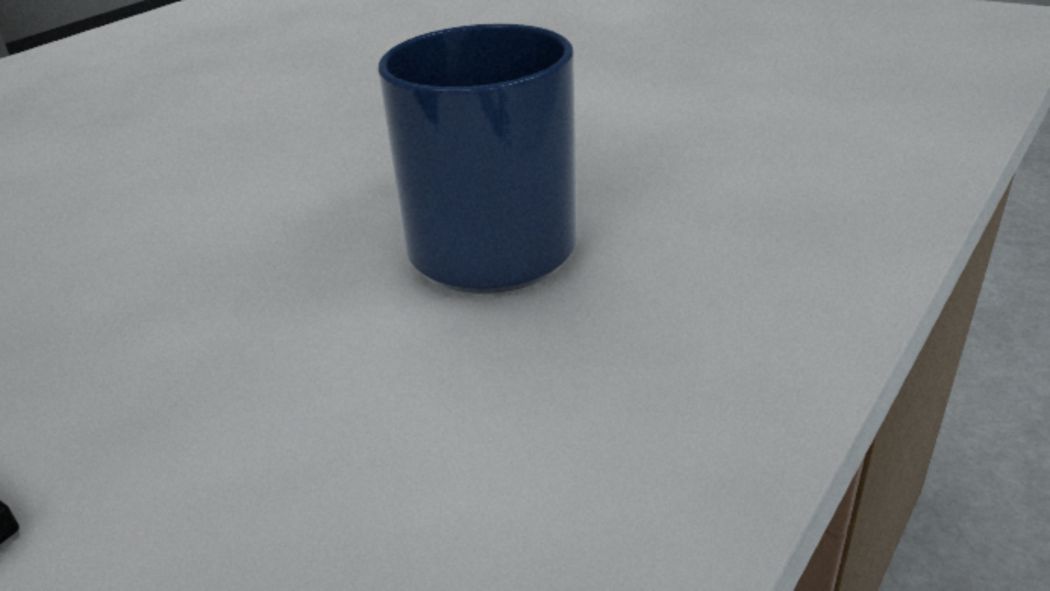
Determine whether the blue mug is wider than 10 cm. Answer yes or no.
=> no
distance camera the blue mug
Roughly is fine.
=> about 32 cm
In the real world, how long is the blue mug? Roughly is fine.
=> about 12 cm
